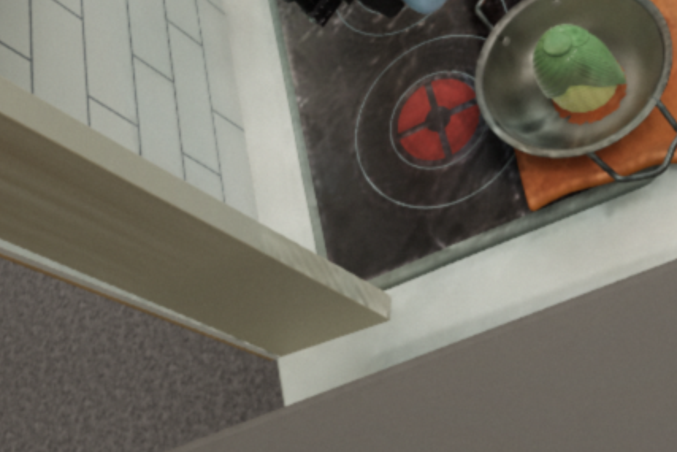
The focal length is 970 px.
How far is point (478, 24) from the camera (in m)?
0.561
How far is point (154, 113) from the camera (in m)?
0.533
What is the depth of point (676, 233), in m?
0.462
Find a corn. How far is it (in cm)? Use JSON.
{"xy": [563, 72], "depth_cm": 46.3}
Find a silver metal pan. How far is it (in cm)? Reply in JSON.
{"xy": [533, 113], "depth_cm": 50.7}
